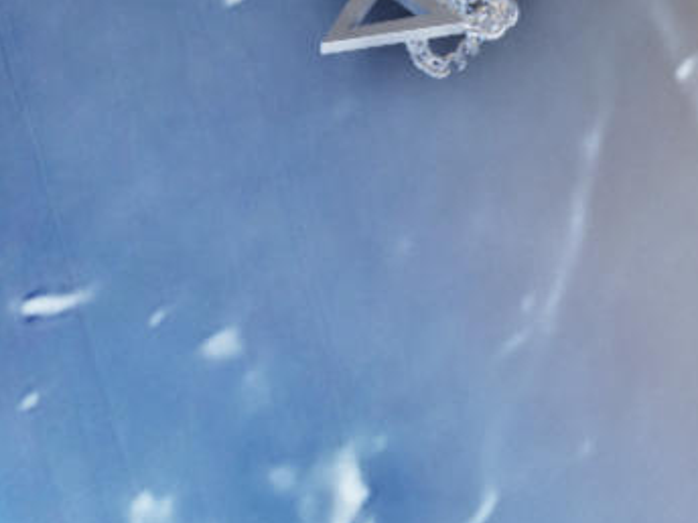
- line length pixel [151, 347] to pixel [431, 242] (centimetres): 5
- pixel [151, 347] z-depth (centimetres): 21
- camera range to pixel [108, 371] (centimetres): 21
